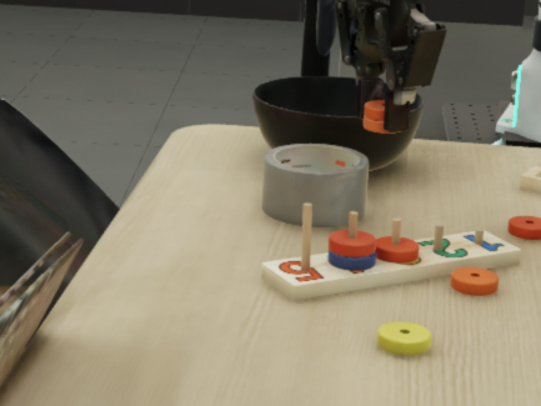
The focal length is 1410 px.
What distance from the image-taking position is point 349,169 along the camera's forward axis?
1.212 m

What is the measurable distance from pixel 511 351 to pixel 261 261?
0.235 m

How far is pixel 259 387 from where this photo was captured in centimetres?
90.8

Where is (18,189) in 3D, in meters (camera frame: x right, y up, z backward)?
(-0.284, 0.016, -1.595)

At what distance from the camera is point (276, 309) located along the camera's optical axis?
1.034 m

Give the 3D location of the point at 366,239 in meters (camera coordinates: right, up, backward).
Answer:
(0.074, -0.028, -1.088)

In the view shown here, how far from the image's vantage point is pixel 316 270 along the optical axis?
107.7 cm

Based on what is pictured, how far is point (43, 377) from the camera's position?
35.74 inches

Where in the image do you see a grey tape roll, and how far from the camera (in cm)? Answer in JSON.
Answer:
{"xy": [344, 174], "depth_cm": 120.1}

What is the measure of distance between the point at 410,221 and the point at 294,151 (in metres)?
0.124

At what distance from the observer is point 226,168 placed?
53.92 inches

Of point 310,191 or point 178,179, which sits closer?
point 310,191

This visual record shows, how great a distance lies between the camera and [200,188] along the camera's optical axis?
1.305 metres

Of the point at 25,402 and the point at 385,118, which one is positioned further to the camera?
the point at 385,118

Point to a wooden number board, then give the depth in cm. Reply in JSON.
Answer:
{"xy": [447, 256], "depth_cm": 112.0}

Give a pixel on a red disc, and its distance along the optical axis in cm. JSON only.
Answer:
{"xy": [397, 251], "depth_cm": 109.6}

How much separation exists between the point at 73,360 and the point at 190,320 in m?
0.105

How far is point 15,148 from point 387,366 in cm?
84.0

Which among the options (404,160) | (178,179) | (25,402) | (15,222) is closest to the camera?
(25,402)

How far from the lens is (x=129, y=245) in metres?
1.149
